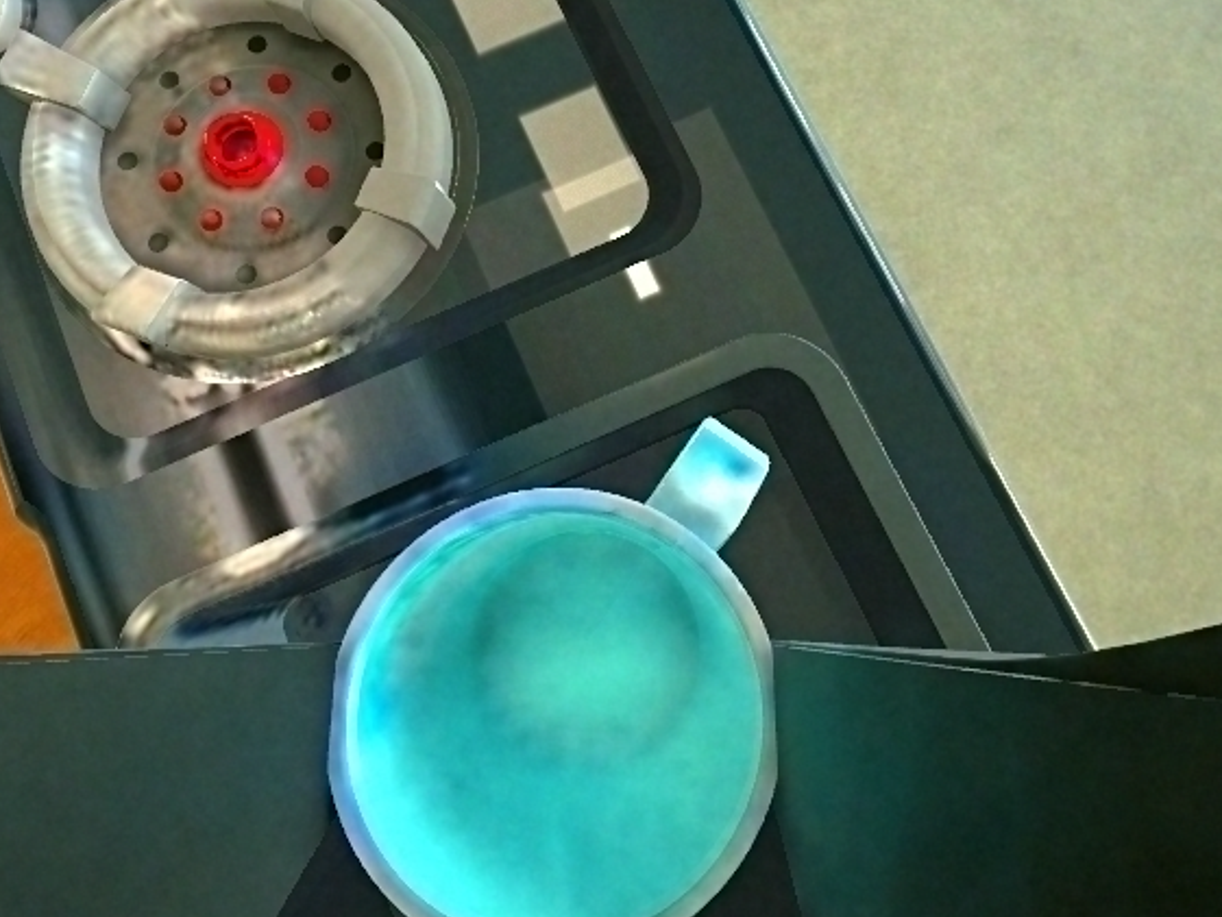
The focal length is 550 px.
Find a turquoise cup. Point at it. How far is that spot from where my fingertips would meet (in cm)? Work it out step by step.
Where the fingertips would meet: pixel (567, 666), depth ≈ 9.0 cm
Turquoise cup: pixel (508, 769), depth ≈ 9.9 cm
Forward = object depth − fingertip depth = 9.9 − 9.0 = 0.9 cm
Right of the fingertips ≈ -1.2 cm
Down from the fingertips ≈ 2.2 cm
Straight-line distance = √(forward² + right² + down²) = √(0.9² + (-1.2)² + 2.2²) = 2.7 cm
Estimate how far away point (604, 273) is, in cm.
10.8
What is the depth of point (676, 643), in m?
0.111
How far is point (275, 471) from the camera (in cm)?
10.3
